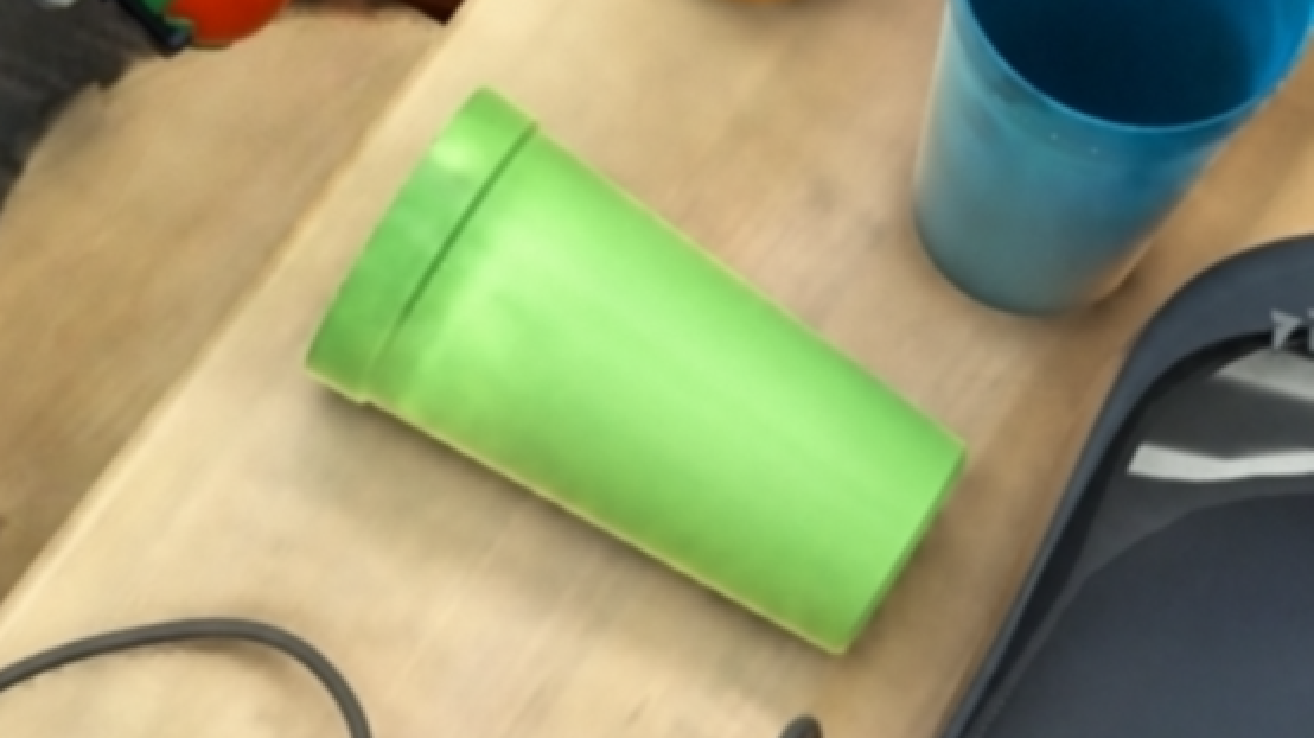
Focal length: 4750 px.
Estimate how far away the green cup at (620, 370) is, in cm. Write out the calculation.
Actual span ≈ 15.3 cm
Endpoints: (382, 218), (910, 555)
Span in pixels = √((910 - 382)² + (555 - 218)²) = 626 px
Depth = focal length × actual span / span in pixels = 4750 × 15.3 / 626 = 116.1 cm
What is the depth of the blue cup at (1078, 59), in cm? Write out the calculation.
Actual span ≈ 8.1 cm
Endpoints: (941, 37), (1275, 91)
Span in pixels = √((1275 - 941)² + (91 - 37)²) = 338 px
Depth = focal length × actual span / span in pixels = 4750 × 8.1 / 338 = 113.8 cm
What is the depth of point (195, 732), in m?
1.193
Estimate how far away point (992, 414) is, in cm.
124.0
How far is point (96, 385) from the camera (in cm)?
143.3
